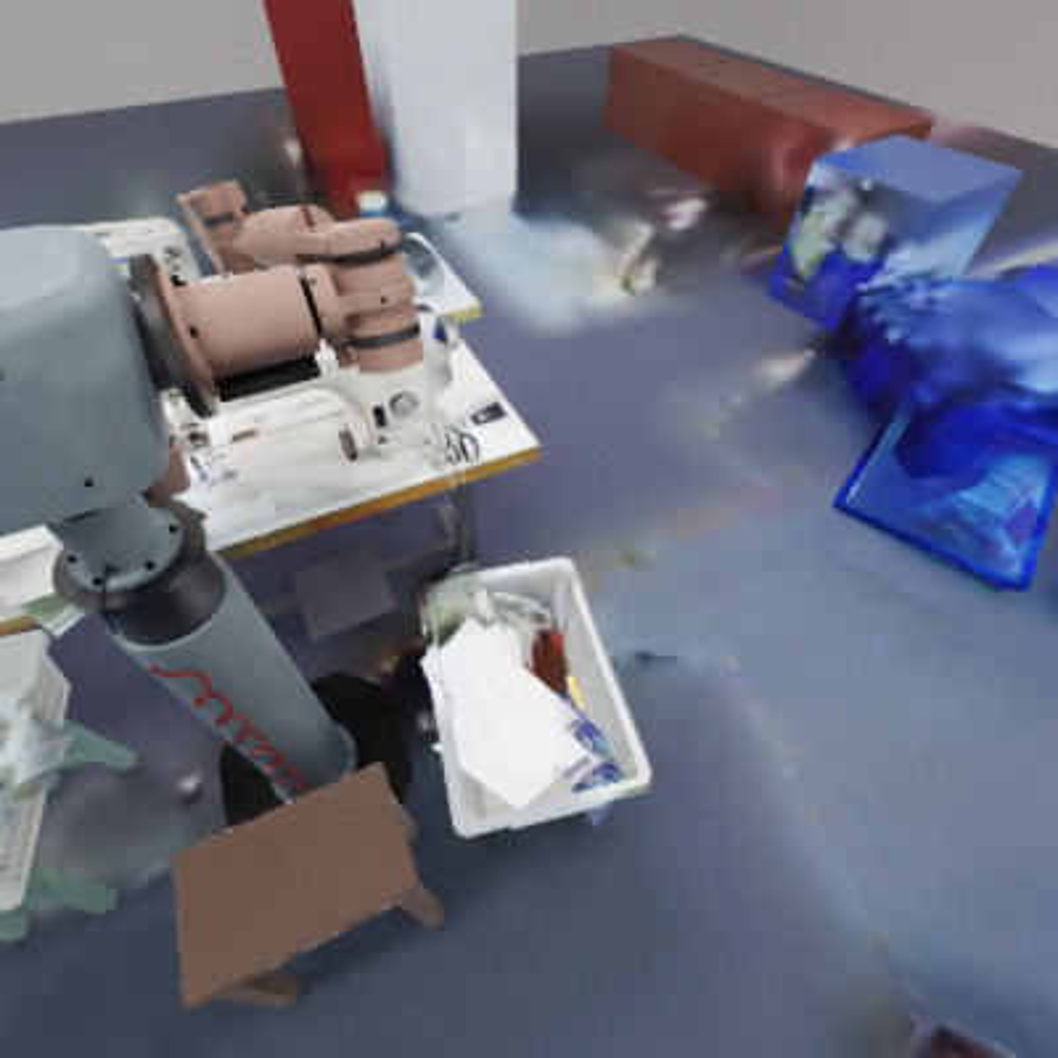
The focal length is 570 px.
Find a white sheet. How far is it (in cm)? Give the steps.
Position in the image: (490, 733)
Edges: (455, 625), (544, 787)
Apparent span = sqrt((544 - 455)^2 + (787 - 625)^2) = 185 px
True span ≈ 35.1 cm
Distance = focal length * true span / apparent span = 570 * 35.1 / 185 = 108.1 cm
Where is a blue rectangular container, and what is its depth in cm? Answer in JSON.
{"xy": [958, 567], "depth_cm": 160.1}
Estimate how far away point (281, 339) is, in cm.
60.0
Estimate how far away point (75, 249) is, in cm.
51.0
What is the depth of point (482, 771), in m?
1.010
